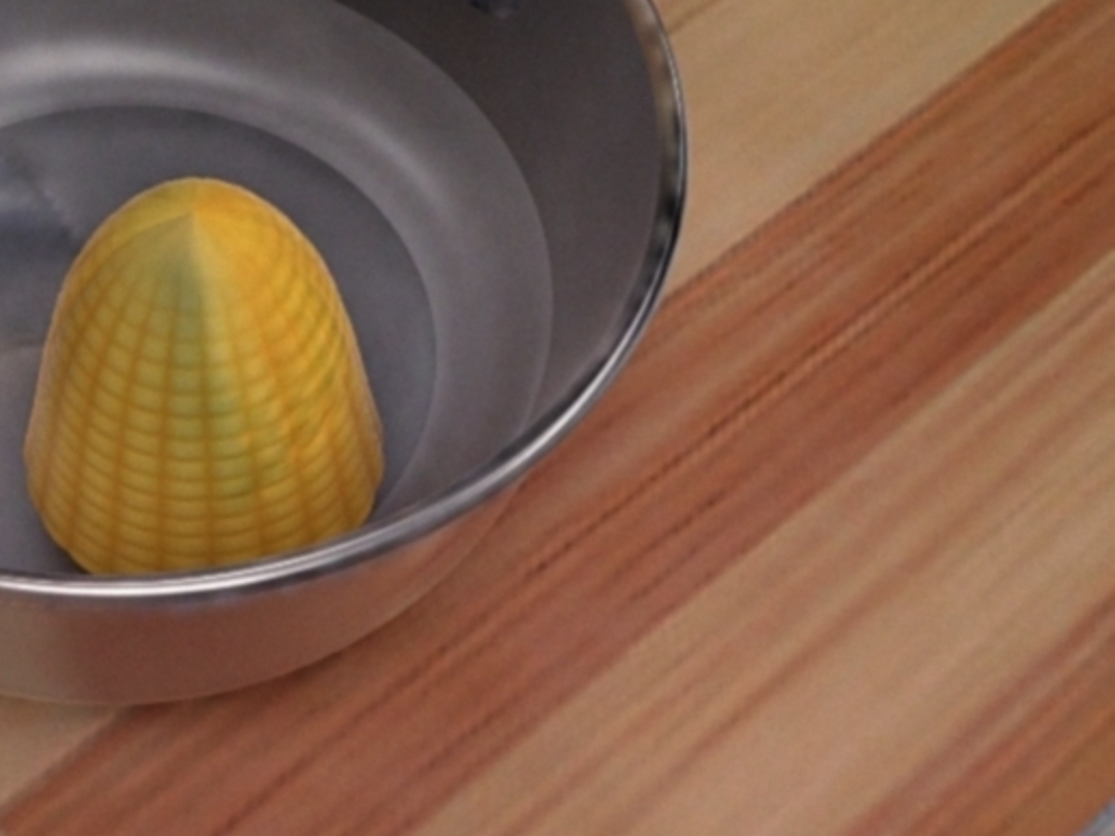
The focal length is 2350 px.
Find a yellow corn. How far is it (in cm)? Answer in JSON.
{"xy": [169, 424], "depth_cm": 23.7}
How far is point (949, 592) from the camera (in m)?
0.260
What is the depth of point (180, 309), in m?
0.231
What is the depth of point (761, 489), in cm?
26.7
